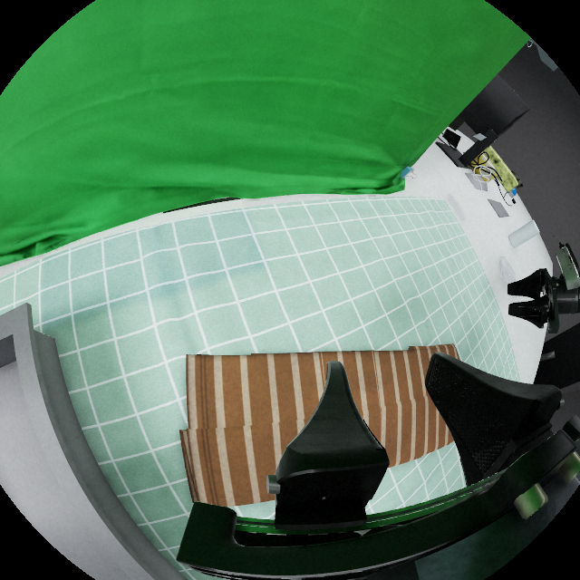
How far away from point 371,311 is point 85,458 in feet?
1.225

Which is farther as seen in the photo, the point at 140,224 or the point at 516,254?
the point at 516,254

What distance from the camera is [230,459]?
181 mm

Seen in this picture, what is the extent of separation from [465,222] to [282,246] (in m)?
0.609

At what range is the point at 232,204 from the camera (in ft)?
0.977

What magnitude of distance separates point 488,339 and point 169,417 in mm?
610

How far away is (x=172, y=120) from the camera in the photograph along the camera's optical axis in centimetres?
18.7

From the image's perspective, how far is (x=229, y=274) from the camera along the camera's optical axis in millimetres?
261

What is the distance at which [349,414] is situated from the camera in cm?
6.4

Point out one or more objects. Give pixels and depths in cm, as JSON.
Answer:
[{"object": "clear plastic bag", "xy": [504, 265], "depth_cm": 55.3}]

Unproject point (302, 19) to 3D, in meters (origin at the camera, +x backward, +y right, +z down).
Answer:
(-0.118, 0.011, -0.246)

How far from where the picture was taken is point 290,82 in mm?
192

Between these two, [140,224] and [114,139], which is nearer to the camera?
[114,139]

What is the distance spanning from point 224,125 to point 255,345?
0.250m

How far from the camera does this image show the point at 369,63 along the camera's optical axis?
18.3 cm

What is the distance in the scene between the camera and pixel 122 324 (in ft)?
0.661

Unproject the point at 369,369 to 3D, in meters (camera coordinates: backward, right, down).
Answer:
(-0.271, 0.096, 0.096)

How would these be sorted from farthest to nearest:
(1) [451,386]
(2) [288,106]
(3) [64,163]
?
(2) [288,106] → (3) [64,163] → (1) [451,386]
